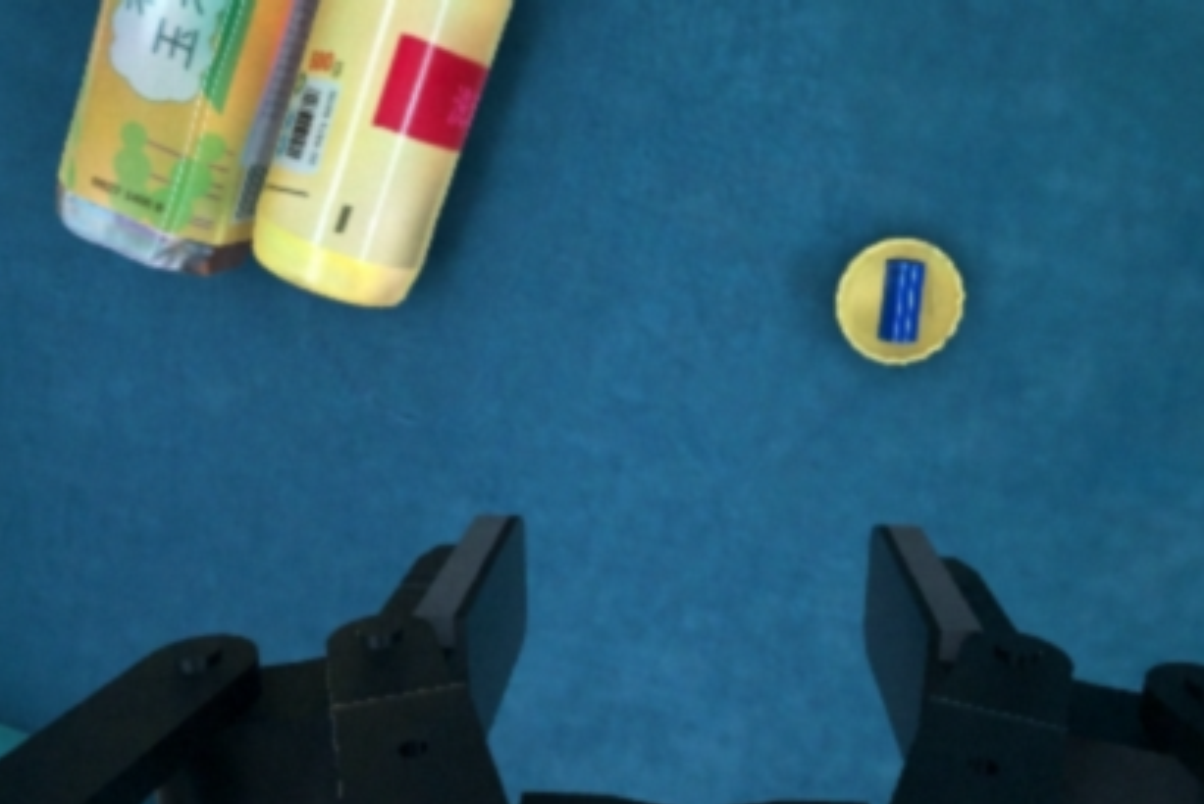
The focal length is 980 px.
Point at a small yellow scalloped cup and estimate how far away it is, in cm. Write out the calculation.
Pixel: (946, 287)
Edges: (836, 301), (962, 301)
Apparent span = 962 - 836 = 126 px
Actual span ≈ 4.7 cm
Depth = focal length * actual span / apparent span = 980 * 4.7 / 126 = 36.6 cm
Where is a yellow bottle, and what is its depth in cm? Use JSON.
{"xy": [381, 201], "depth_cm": 32.9}
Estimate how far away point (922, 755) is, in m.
0.08
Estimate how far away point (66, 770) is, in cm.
8.7
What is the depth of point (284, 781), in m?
0.10
